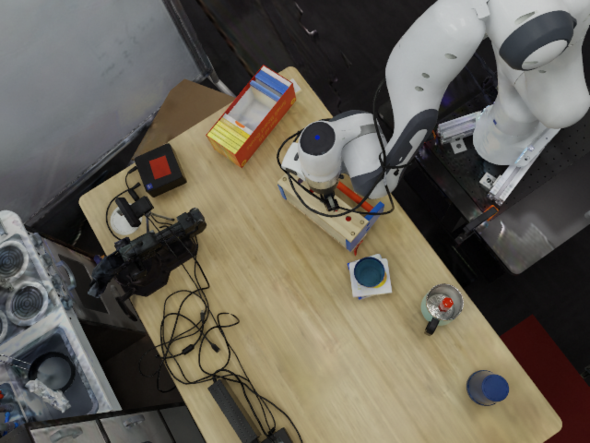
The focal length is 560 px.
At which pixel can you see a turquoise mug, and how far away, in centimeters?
(436, 298), 143.0 centimeters

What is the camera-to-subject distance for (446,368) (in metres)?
1.393

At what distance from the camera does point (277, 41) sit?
8.669 ft

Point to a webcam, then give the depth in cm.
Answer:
(145, 208), 145.8 cm

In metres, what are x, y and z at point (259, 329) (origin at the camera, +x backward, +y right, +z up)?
(-1.471, -0.093, -0.282)

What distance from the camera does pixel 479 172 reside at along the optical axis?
1500 mm

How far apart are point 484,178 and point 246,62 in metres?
1.495

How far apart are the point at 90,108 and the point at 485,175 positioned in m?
1.409

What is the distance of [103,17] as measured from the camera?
70.60 inches

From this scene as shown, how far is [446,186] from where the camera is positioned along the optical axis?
4.944ft

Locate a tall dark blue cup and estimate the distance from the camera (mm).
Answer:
[483,387], 1260 mm

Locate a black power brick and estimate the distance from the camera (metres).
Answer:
(226, 394), 1.371 metres

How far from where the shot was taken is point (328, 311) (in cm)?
146.4

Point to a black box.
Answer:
(158, 172)

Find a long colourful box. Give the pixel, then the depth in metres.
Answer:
[242,110], 1.637 metres

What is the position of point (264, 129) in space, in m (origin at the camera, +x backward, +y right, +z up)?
(-1.577, -0.087, 0.258)

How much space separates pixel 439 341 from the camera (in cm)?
141.3

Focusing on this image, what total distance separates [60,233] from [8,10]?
1.160 meters

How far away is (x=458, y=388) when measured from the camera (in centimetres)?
137.7

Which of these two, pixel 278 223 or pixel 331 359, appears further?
pixel 278 223

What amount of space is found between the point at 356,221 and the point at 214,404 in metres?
0.590

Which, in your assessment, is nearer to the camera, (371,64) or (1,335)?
(1,335)

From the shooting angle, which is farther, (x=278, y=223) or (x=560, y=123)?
(x=278, y=223)
